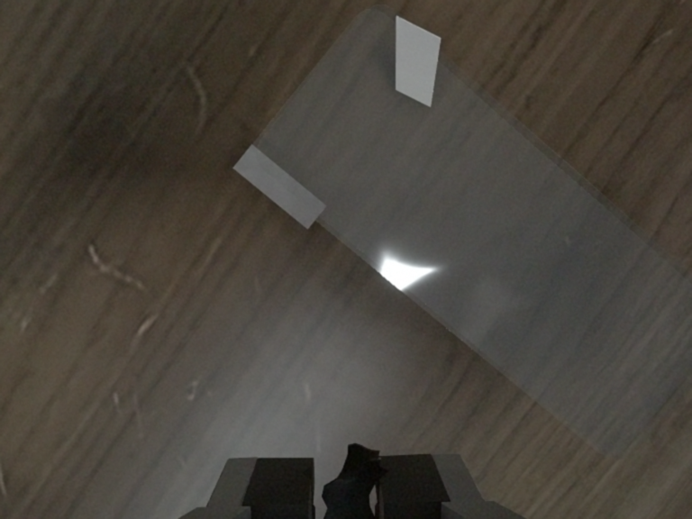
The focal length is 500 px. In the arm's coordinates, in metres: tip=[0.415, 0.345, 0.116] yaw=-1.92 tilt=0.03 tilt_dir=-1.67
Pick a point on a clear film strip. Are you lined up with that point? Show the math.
Clear film strip: at (545, 272)
Going straight down, the gripper lands at: (334, 375)
Offset right in the picture ≈ 0.064 m
Offset up in the picture ≈ 0.031 m
Picture right, in the arm's axes = (cos(yaw), sin(yaw)) = (cos(-1.92), sin(-1.92)) = (-0.342, -0.940)
Picture up, in the arm's axes = (-sin(yaw), cos(yaw)) = (0.940, -0.342)
Move = offset right × picture right + offset up × picture up = 0.064 × (-0.342, -0.940) + 0.031 × (0.940, -0.342) = (0.007, -0.071) m
Goal = tip + move = (0.415, 0.345) + (0.007, -0.071) = (0.422, 0.274) m
Length of the move = √(0.007² + (-0.071)²) = 0.071 m
Lined up (within 0.02 m)? 0.071 ≥ 0.02, so no
